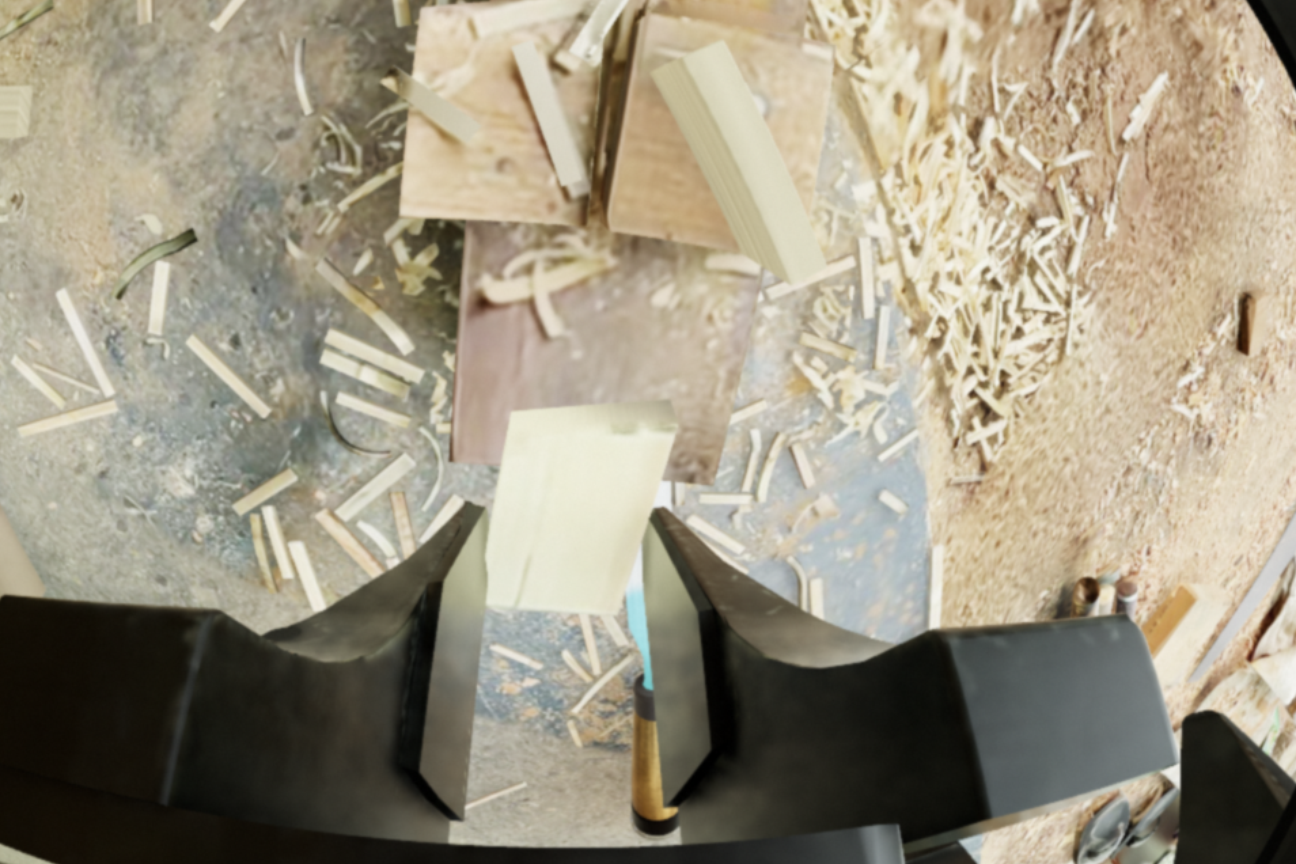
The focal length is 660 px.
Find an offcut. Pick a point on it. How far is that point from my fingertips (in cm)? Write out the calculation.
Where the fingertips would meet: pixel (563, 501), depth ≈ 14.4 cm
Offcut: pixel (561, 510), depth ≈ 13.9 cm
Forward = object depth − fingertip depth = 13.9 − 14.4 = -0.5 cm
Right of the fingertips ≈ 0.0 cm
Down from the fingertips ≈ 0.2 cm
Straight-line distance = √(forward² + right² + down²) = √((-0.5)² + 0.0² + 0.2²) = 0.5 cm
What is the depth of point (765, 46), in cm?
11.0
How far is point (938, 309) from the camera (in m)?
0.30
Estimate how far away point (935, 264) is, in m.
0.29
